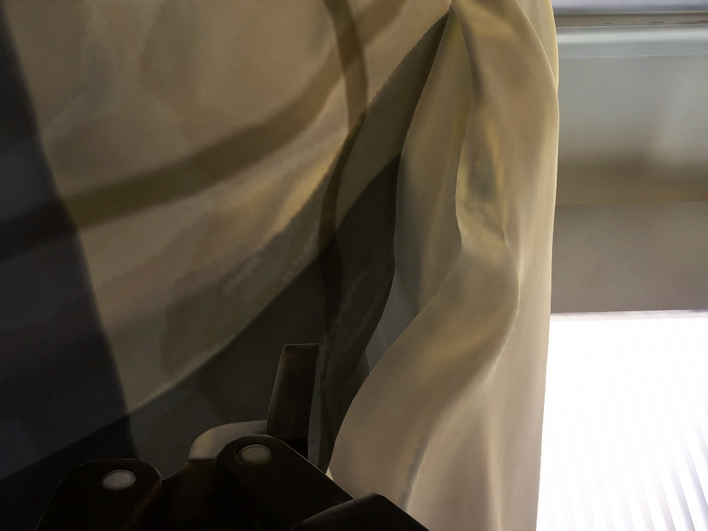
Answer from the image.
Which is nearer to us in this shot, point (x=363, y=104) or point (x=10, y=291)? point (x=10, y=291)
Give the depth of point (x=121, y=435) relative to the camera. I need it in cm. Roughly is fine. 22
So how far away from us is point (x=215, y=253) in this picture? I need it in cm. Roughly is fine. 18
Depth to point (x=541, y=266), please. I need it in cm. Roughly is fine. 27
